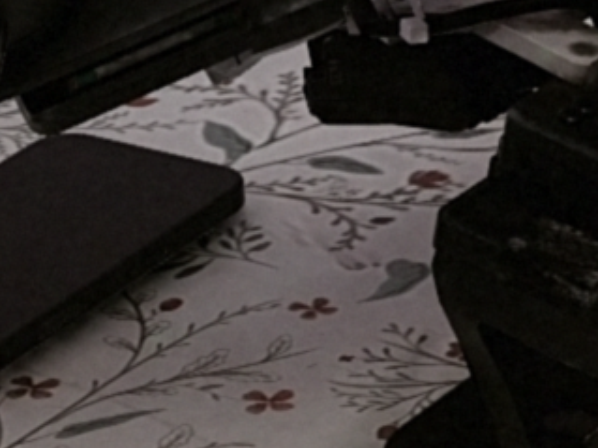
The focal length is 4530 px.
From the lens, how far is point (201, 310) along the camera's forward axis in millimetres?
1218

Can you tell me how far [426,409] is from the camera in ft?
3.713

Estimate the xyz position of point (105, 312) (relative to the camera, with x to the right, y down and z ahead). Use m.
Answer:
(-0.052, 0.024, 1.219)

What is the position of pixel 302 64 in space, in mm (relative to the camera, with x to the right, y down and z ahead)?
(1, -48, 1370)

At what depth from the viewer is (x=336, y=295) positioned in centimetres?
122.3

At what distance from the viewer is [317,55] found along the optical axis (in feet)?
3.647

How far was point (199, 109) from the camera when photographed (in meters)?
1.342

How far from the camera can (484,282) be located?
3.354ft

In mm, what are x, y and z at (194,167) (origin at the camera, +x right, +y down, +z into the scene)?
(-29, -16, 1273)

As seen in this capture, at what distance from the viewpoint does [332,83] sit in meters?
1.096

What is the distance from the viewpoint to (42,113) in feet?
2.901

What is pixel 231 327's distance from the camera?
1208 mm
